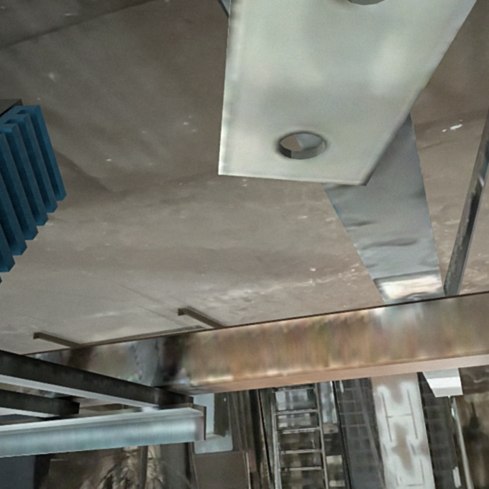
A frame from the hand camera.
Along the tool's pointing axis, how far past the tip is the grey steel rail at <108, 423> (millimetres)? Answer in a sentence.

To be level with the grey steel rail at <108, 423>, the gripper must still advance 148 millimetres.

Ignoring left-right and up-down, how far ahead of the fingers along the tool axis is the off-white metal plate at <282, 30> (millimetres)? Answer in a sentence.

To be level with the off-white metal plate at <282, 30>, the gripper must still advance 37 millimetres.

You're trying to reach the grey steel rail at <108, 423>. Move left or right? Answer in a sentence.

To bring the tool in line with the grey steel rail at <108, 423>, nudge it left.

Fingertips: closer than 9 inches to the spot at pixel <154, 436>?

No.

